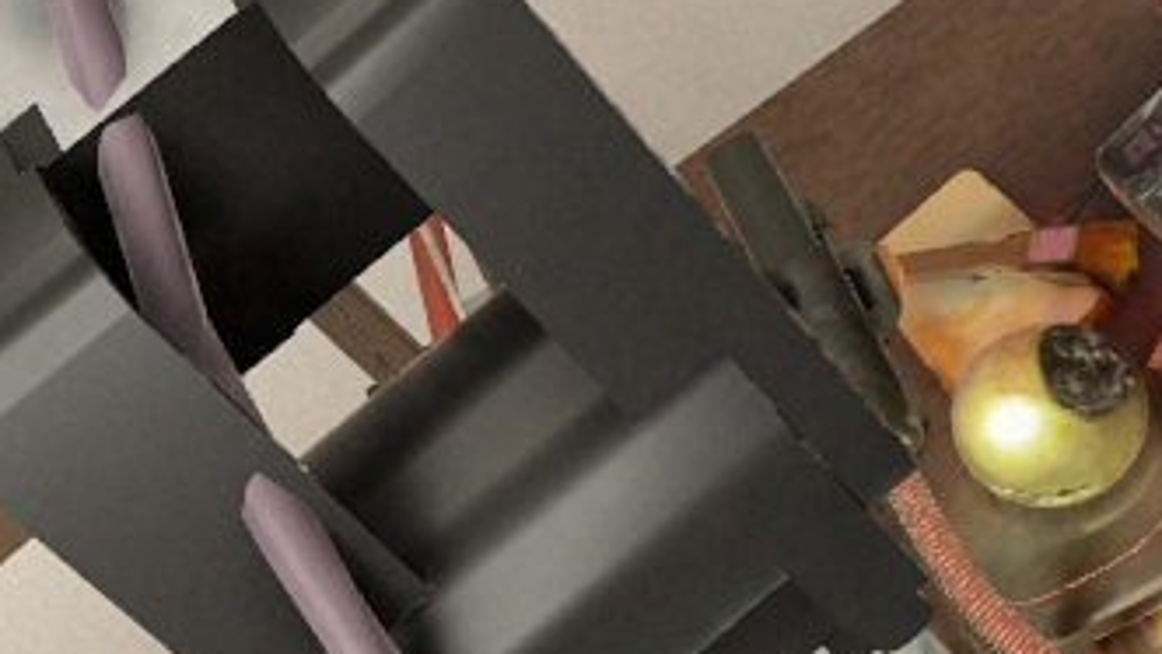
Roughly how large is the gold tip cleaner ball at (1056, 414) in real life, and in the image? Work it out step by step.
Actual size ≈ 7.2 cm
Endpoints: (952, 414), (1147, 414)
Apparent size = 1147 − 952 = 195 px
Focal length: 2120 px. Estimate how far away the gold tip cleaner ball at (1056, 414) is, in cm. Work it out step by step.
Distance = focal length × actual size ÷ apparent size = 2120 × 7.2 ÷ 195 = 78.3 cm
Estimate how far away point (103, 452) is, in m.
0.26
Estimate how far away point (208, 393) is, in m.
0.27
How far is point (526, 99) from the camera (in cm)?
26.7
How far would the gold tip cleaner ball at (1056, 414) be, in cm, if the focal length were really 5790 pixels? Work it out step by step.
Distance = focal length × actual size ÷ apparent size = 5790 × 7.2 ÷ 195 = 213.8 cm
